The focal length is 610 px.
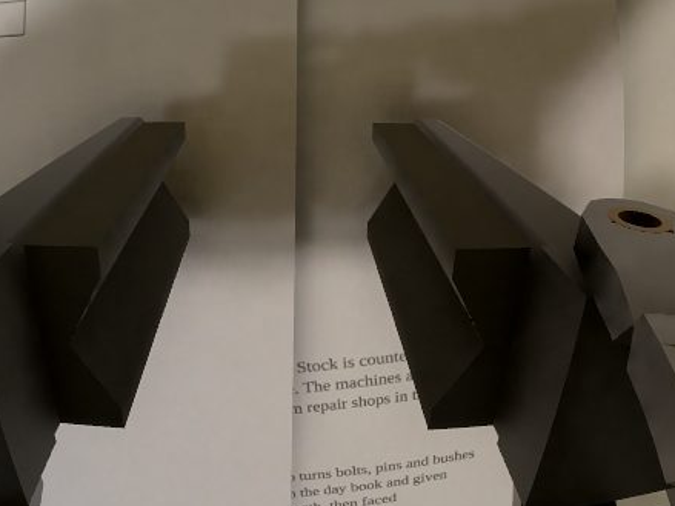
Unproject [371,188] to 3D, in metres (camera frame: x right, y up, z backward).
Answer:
(0.007, 0.013, -0.122)

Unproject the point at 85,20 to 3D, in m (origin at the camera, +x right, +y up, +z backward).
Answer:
(-0.049, 0.045, -0.105)

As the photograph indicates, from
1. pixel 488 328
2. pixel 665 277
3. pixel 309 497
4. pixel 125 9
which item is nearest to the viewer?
pixel 665 277

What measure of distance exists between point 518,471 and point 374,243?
0.176 feet

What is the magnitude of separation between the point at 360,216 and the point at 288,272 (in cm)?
1.9

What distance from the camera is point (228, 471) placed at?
0.451 feet

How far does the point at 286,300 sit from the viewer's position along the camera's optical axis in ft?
0.404

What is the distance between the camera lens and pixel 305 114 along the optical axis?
116 millimetres

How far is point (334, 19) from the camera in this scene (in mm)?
112

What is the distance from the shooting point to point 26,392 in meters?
0.051

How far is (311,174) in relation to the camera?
12.0 cm

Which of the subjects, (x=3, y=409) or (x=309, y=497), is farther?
(x=309, y=497)

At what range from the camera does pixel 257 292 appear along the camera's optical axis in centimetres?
12.2

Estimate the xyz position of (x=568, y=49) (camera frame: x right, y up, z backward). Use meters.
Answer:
(0.050, 0.042, -0.117)

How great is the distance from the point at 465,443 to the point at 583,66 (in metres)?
0.092

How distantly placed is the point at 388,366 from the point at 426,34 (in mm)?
72

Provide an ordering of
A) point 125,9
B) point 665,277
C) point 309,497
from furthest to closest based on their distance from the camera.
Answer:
point 309,497, point 125,9, point 665,277

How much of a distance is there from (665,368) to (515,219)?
0.109 ft

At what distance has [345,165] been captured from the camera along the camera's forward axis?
0.394 ft

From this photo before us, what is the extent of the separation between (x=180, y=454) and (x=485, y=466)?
7.6 cm

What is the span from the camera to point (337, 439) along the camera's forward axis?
140mm

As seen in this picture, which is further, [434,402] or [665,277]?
[434,402]

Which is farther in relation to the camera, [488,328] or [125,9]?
[125,9]
